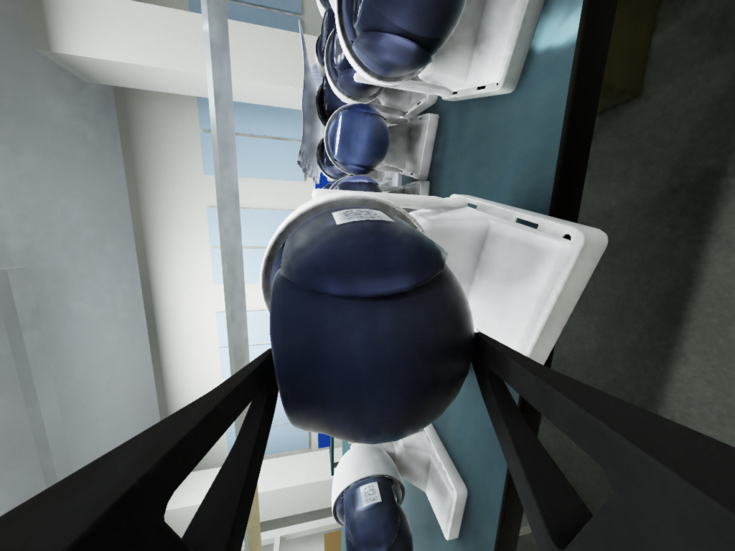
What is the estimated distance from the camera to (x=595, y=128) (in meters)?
0.899

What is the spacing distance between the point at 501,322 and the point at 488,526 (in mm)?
320

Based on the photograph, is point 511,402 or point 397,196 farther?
point 397,196

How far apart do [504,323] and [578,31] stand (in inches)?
9.73

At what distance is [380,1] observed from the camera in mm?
186

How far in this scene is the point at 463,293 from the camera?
0.340ft

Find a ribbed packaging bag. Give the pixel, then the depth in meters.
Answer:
[309, 122], 0.566 meters

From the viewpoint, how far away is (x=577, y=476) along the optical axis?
0.976 meters

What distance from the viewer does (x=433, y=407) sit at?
86 mm

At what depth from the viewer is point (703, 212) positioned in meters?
0.655

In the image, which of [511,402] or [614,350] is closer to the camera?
[511,402]

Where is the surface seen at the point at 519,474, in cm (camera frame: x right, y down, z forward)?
(4.9, 6.4, 8.0)

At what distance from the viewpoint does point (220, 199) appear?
61.7 cm

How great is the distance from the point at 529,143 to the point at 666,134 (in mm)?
890

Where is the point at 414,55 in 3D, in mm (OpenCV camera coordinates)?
(41, -190, 214)

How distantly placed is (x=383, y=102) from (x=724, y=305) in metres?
0.973

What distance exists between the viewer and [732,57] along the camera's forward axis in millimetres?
606

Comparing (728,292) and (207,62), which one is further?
(728,292)
